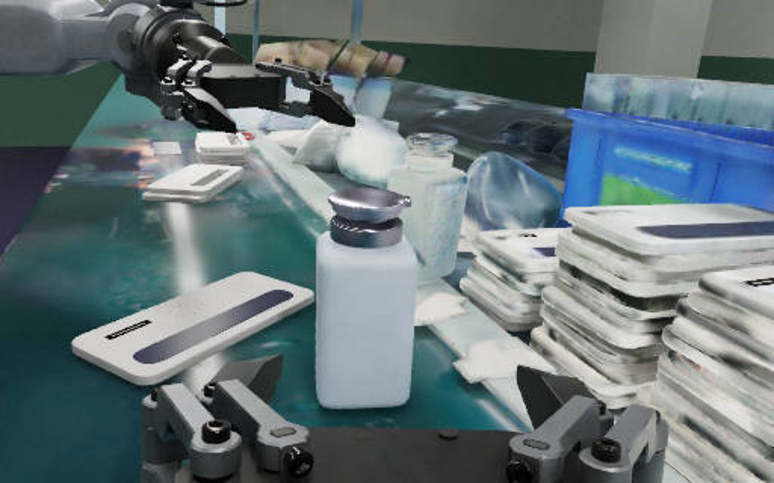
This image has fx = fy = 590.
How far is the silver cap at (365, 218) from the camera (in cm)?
32.6
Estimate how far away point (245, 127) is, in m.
1.299
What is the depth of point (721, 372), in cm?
27.5
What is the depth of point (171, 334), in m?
0.389
